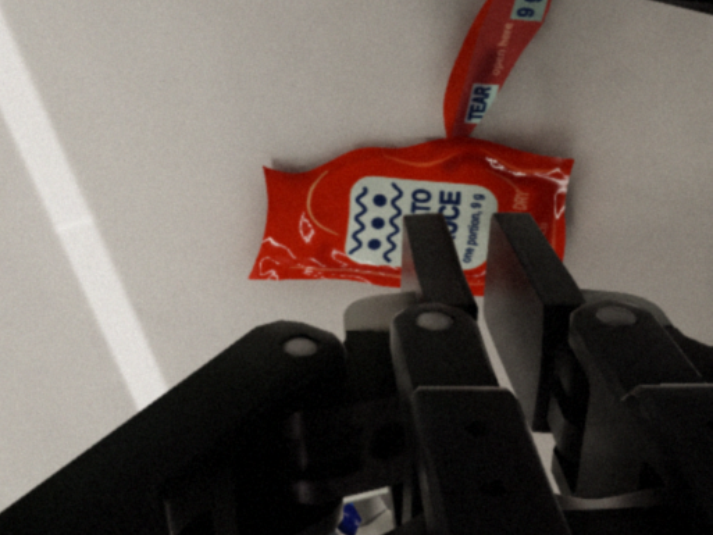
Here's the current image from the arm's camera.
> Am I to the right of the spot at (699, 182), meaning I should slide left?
no
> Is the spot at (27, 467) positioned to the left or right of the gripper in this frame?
left
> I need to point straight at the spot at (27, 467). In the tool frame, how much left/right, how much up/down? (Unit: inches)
3.9 in left, 3.1 in down
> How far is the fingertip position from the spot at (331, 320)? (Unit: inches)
2.2 in
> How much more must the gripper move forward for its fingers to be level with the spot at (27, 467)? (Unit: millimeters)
42 mm
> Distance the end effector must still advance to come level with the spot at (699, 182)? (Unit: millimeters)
38 mm
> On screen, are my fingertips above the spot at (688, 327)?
yes
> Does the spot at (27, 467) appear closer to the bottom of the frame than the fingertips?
yes
